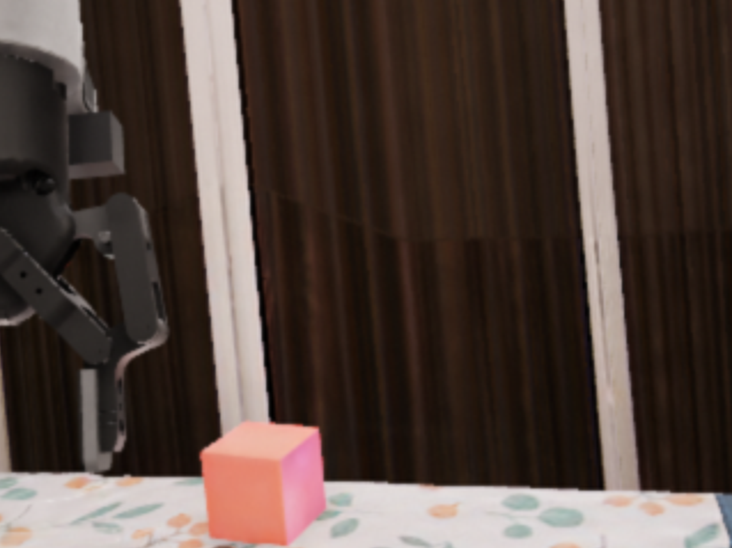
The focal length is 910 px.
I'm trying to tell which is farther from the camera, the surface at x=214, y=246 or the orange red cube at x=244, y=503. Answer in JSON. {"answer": "surface at x=214, y=246"}
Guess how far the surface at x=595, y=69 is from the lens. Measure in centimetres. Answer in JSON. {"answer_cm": 116.3}
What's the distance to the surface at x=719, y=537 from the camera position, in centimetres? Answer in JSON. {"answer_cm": 67.8}
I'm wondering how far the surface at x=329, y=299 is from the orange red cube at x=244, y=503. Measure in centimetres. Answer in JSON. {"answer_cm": 36.2}
